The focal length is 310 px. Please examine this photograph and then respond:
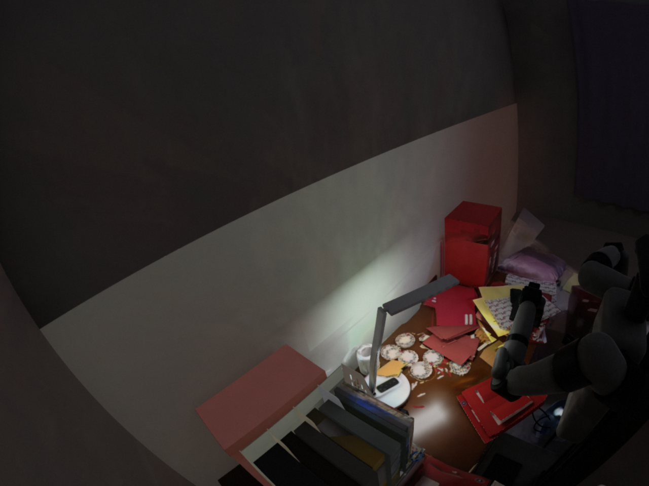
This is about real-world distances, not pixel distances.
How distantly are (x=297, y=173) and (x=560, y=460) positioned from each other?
4.308 feet

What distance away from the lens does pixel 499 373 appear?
1.870 feet

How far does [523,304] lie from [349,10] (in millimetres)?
966

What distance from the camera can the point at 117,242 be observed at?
0.47m

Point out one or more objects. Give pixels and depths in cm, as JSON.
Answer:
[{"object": "dark grey book", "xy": [392, 462], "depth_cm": 53.2}, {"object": "big red box", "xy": [477, 244], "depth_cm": 121.3}, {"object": "thick dark book", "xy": [288, 473], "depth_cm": 49.5}]

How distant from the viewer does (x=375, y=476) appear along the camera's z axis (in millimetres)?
469

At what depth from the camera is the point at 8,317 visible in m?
0.28

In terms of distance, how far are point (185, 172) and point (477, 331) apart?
113.1cm

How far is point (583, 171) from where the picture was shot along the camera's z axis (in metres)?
1.88

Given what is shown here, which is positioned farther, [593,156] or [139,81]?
[593,156]

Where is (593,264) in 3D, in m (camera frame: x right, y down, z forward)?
(0.675, 0.053, 0.565)

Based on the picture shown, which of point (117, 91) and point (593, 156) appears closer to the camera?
point (117, 91)

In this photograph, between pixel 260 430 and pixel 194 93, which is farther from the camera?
pixel 260 430

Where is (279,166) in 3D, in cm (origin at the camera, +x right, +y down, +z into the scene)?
(-10.4, -17.6, 69.1)

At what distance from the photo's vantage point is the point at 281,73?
0.63 metres

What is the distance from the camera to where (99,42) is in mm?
354

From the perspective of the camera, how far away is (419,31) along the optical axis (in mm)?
958

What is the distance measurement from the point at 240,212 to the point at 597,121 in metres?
2.67
